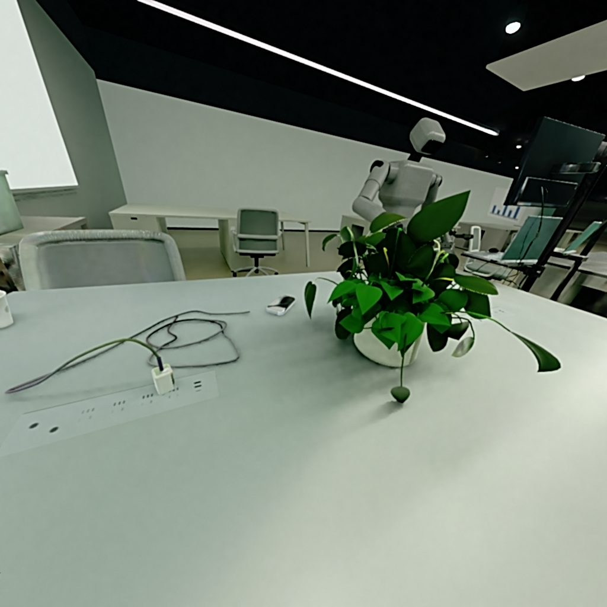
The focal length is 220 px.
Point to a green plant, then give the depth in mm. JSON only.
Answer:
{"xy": [407, 284], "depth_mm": 478}

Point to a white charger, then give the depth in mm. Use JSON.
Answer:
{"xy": [165, 382], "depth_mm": 409}

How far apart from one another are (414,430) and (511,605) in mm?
193

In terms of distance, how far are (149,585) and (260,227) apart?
251.7cm

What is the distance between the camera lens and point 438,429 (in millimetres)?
412

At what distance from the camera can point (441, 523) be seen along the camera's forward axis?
289mm

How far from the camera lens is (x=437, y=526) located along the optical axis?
0.287m

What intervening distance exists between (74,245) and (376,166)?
4.699ft

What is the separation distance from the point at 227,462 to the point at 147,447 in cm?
12.5

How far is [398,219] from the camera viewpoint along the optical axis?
44.0cm

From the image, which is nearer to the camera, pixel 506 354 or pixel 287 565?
pixel 287 565

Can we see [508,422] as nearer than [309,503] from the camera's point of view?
No

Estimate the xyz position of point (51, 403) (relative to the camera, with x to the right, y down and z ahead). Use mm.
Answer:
(-438, 174, 379)

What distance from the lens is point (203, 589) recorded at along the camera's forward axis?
0.733 ft

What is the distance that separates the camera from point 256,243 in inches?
100.04

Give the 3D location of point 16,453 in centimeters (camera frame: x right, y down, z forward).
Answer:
(-40.8, 21.3, 31.1)

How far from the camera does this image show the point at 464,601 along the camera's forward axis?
234 millimetres

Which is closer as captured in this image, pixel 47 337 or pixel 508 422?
pixel 508 422

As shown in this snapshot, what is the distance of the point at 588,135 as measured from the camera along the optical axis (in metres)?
1.116
